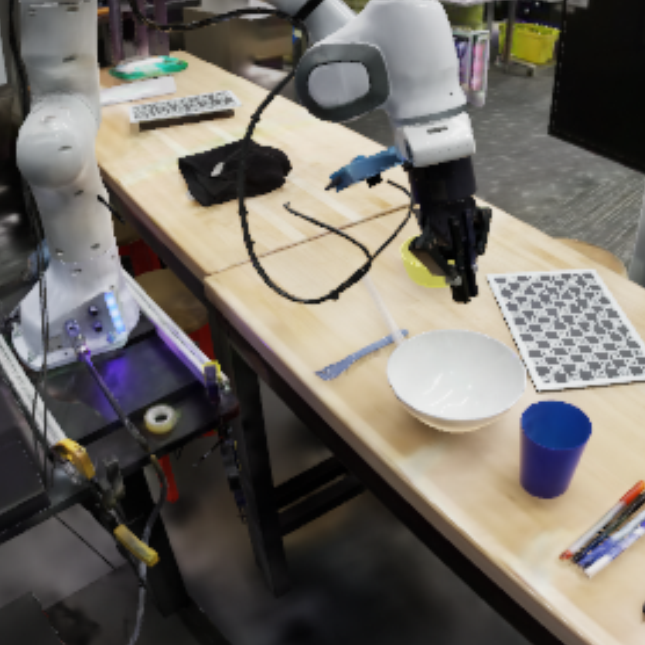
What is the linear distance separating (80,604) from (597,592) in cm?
135.7

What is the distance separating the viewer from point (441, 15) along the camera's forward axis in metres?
0.684

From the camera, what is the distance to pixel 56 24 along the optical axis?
84.2 cm

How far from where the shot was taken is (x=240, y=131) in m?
1.787

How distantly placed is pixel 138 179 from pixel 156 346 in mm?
582

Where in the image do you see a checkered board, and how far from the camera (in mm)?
[599,349], 1004 mm

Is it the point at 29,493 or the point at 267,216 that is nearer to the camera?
the point at 29,493

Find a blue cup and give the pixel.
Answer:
[544, 469]

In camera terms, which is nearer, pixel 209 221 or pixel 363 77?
pixel 363 77

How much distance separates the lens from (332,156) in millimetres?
1630

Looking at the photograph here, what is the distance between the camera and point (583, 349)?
100.6 cm

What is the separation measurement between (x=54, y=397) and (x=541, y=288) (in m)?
0.801

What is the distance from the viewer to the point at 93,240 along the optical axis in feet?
3.414

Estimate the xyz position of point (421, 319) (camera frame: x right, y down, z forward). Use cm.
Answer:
(15.3, -0.5, 109.8)

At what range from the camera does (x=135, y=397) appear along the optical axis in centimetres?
103.4

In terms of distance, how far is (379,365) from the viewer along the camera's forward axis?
1.010m

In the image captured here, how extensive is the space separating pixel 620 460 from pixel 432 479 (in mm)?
243

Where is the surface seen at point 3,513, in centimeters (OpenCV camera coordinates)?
(-41.8, 24.3, 83.9)

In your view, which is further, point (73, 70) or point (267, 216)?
point (267, 216)

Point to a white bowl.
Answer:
(462,370)
